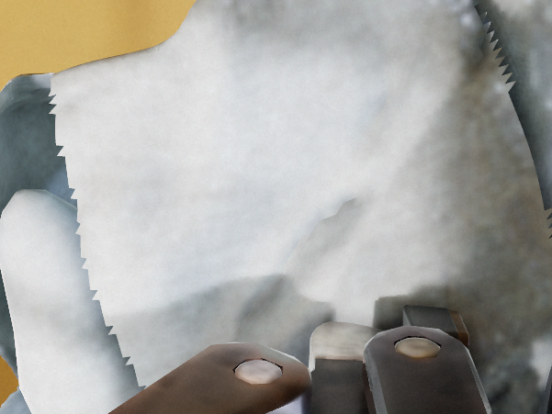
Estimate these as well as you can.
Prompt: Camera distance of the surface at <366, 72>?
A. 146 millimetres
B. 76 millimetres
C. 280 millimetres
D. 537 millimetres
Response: A.

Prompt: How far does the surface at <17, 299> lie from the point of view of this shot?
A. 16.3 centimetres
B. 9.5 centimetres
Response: A.

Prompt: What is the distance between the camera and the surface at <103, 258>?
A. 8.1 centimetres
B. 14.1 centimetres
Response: B.

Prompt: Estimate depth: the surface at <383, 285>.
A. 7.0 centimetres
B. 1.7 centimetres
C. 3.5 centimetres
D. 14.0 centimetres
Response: D.

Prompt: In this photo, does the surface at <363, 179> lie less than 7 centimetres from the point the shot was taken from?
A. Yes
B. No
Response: B.

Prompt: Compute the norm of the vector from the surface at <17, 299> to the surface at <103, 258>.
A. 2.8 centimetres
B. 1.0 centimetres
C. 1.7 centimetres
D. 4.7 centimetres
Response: A.

